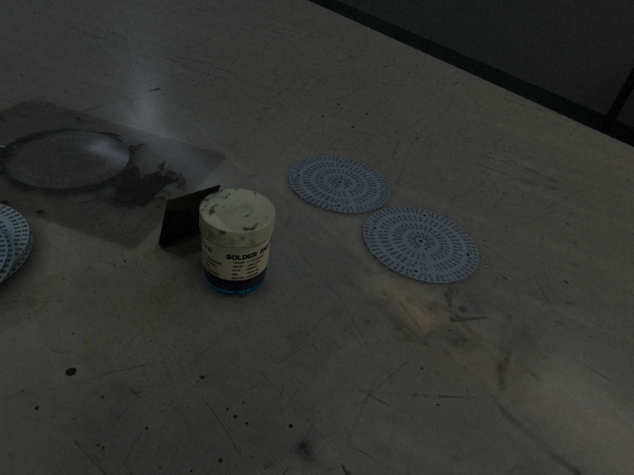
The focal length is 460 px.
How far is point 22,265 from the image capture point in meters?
0.397

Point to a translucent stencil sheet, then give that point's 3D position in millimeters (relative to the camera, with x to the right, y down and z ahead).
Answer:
(79, 187), at (-251, -53, 490)

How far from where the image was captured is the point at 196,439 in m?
0.305

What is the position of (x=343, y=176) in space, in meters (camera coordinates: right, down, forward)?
(0.033, -0.077, 0.587)

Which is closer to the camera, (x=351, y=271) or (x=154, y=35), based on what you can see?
(x=351, y=271)

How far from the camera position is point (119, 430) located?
302mm

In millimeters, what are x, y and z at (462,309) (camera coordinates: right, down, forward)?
(137, 68, 436)

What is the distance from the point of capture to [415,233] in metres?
0.515

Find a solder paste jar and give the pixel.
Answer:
[250, 219]

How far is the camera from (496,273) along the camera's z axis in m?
0.486

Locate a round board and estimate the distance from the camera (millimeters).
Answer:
(386, 237), 503 millimeters

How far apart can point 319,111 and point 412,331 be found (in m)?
0.443

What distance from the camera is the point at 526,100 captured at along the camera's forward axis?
36.54 inches

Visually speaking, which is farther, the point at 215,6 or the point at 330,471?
the point at 215,6

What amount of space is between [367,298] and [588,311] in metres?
0.225

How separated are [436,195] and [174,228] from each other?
1.089 feet

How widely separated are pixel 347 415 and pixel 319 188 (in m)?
0.293

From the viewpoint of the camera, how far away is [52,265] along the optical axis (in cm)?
40.4

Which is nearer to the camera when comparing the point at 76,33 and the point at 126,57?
the point at 126,57

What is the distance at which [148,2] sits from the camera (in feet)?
3.518
